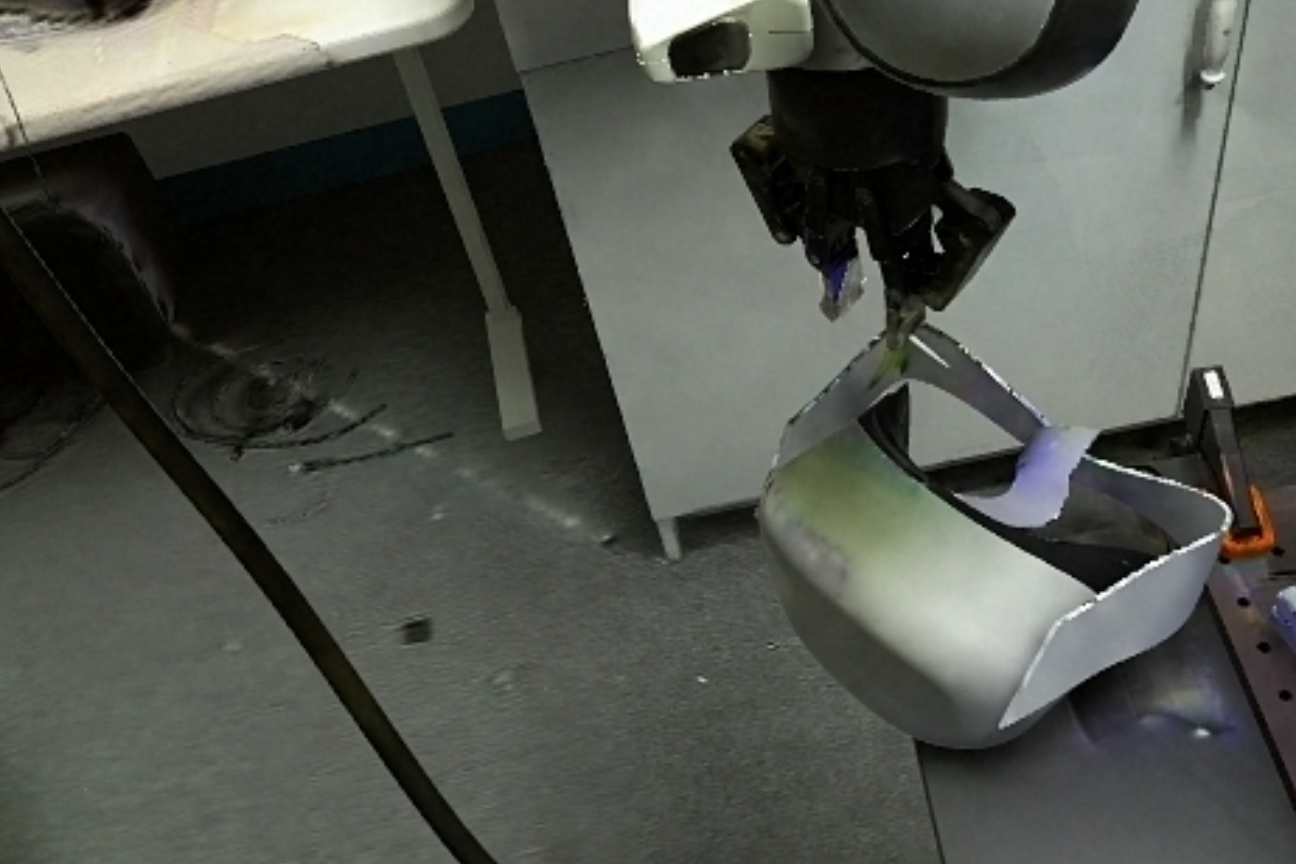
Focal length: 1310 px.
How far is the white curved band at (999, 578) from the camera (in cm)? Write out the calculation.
Physical size ≈ 18.7 cm
Opposite edges: (779, 445), (1127, 656)
Size in pixels = √((1127 - 779)² + (656 - 445)²) = 407 px
Depth = focal length · physical size / size in pixels = 1310 · 18.7 / 407 = 60.2 cm
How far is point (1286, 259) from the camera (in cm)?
131.8
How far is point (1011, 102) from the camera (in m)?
1.148
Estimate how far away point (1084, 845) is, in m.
0.586
